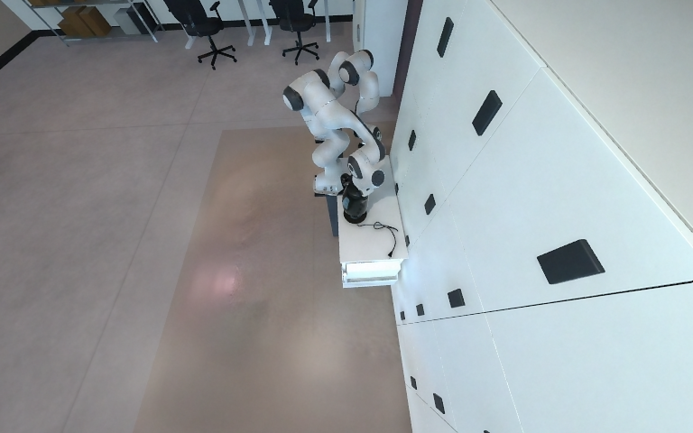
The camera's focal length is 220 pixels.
how far away is the spot at pixel (587, 23) from the camera in this shot
[centimeters] Return JSON. -> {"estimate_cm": 46.4}
What's the camera depth reading for the spot at pixel (531, 105)? [centimeters] Return JSON. -> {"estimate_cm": 41.9}
Need depth of the spot at pixel (184, 235) from the camera. [centimeters] Return JSON. -> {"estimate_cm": 219.4}
Say the depth of the spot at pixel (256, 161). [centimeters] Return JSON. -> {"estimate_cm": 263.3}
What's the front-to-back distance from the spot at pixel (569, 323) to the spot at pixel (461, 431), relative to the camera? [centimeters] Return JSON. -> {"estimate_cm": 40.8}
From the spot at pixel (461, 431), how far is the spot at pixel (184, 235)? [centimeters] Return JSON. -> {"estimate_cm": 253.9}
